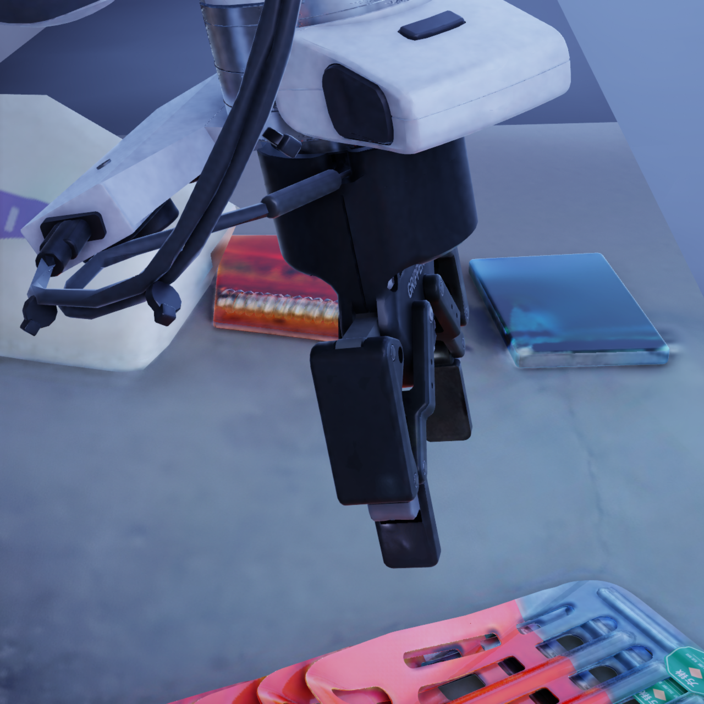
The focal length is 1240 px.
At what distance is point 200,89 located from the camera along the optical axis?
1.611ft

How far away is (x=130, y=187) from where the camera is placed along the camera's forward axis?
0.410 meters

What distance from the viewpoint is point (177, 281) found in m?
1.669

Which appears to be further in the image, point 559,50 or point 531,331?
point 531,331

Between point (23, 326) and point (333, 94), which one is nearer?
point (23, 326)

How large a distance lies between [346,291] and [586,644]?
2.762ft

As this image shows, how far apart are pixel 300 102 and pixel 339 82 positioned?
0.071 ft

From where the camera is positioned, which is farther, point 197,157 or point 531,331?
point 531,331

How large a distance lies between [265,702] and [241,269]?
1.067 meters

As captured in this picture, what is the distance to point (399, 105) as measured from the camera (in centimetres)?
36.0

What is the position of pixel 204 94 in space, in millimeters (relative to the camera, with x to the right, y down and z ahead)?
(-57, -100, 484)

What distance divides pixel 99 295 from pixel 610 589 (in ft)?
3.404

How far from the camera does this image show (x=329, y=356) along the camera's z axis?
1.366 ft

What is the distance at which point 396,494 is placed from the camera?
428mm

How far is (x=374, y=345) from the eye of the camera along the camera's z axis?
413mm

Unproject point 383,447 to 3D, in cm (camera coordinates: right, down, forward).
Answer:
(1.1, 3.3, 42.3)

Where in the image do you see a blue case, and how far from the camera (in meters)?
(541, 299), 1.880 meters

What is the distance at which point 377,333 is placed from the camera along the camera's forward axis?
0.438 m
